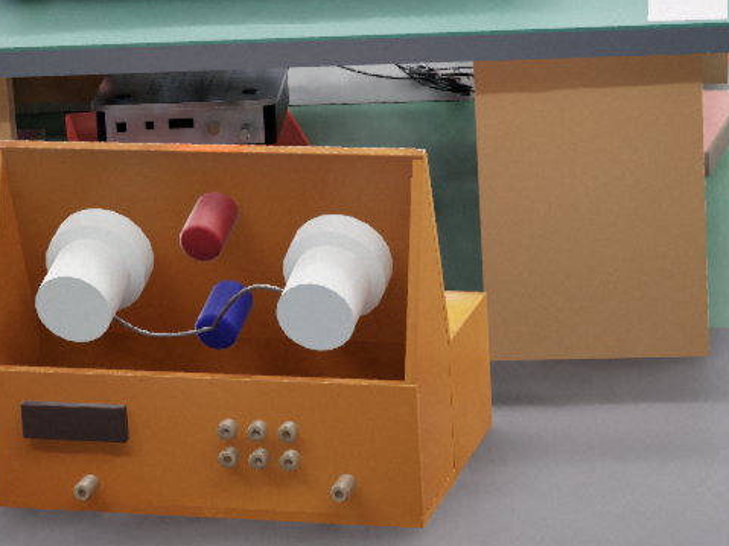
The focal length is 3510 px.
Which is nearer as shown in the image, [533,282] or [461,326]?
[461,326]

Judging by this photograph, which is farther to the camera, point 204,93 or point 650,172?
point 204,93

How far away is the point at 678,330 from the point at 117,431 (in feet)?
1.050

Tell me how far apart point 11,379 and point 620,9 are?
0.361m

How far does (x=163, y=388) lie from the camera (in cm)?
154.9

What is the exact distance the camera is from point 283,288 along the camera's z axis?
5.167ft

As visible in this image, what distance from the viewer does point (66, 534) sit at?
5.091ft

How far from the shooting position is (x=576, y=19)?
5.563 ft

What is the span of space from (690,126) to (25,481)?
0.371 meters

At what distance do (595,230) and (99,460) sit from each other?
0.972ft

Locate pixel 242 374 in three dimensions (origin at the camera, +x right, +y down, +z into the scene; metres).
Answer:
(-0.053, 0.045, 1.543)

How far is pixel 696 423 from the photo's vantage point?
164.4 cm

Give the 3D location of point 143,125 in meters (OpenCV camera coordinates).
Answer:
(-0.132, -0.088, 2.099)

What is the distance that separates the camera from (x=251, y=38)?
5.554ft

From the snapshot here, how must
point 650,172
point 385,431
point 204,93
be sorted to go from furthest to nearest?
point 204,93, point 650,172, point 385,431

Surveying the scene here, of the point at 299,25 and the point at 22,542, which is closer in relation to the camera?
the point at 22,542

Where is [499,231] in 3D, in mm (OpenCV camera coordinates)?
(67, -20, 1726)

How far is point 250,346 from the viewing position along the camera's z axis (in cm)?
159.6

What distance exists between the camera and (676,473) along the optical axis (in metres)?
1.583

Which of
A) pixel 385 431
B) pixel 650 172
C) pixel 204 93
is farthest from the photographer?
pixel 204 93

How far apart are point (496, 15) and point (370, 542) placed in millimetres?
312

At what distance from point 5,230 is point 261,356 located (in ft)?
0.424

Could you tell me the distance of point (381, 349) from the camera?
157.9 centimetres
